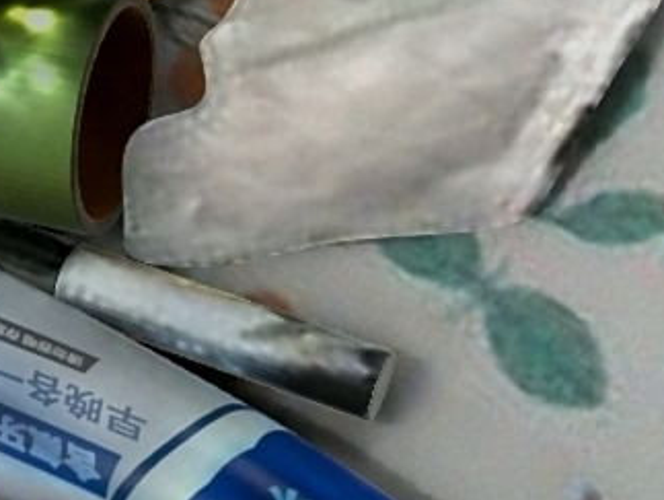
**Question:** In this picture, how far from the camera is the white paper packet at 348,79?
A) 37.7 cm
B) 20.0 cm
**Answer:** A)

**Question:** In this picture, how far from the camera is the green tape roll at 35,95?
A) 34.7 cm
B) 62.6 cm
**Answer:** A)

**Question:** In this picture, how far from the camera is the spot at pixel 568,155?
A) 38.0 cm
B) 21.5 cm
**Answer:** A)

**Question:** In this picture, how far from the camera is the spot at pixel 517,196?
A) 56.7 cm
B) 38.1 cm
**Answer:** B)

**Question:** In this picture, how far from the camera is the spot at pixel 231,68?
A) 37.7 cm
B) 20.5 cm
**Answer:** A)

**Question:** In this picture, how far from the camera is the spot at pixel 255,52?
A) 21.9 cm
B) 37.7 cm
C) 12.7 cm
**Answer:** B)

